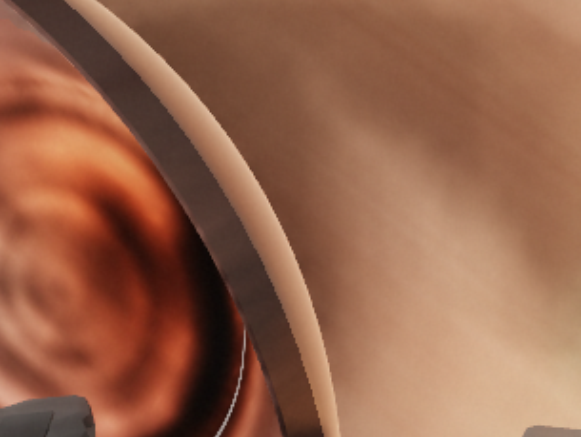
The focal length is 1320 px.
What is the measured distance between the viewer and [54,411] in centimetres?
13.9

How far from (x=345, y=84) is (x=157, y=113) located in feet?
0.192

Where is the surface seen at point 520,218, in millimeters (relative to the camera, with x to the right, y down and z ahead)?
(32, 0, 184)

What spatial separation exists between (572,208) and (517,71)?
0.020 m

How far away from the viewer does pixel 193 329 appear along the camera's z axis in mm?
209

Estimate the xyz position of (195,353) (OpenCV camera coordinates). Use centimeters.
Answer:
(-1.5, 2.1, 21.0)

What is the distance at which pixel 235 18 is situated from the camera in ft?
0.637

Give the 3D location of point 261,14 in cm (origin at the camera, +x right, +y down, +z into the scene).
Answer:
(-0.4, -3.0, 19.2)

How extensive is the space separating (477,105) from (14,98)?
0.076 metres

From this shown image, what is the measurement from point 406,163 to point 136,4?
4.9 centimetres

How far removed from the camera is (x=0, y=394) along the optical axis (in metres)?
0.232

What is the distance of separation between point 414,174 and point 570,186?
0.90 inches

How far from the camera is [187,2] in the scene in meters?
0.197

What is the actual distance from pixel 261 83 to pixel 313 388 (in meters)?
0.065

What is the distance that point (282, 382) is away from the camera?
0.447ft

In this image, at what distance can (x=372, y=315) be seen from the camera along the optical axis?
0.200m

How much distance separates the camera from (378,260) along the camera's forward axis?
0.644ft

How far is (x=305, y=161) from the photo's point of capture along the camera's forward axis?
19.6 centimetres
